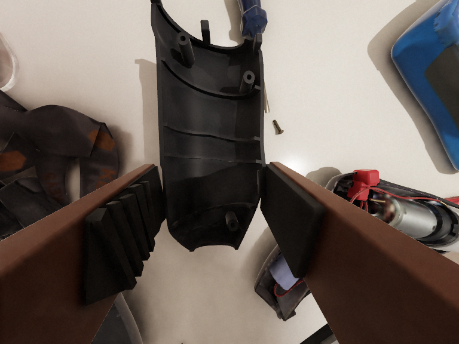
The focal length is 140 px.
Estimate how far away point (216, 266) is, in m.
0.117
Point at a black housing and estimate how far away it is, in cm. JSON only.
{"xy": [195, 180], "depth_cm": 7.7}
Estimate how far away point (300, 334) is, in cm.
13.0
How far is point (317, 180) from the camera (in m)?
0.119
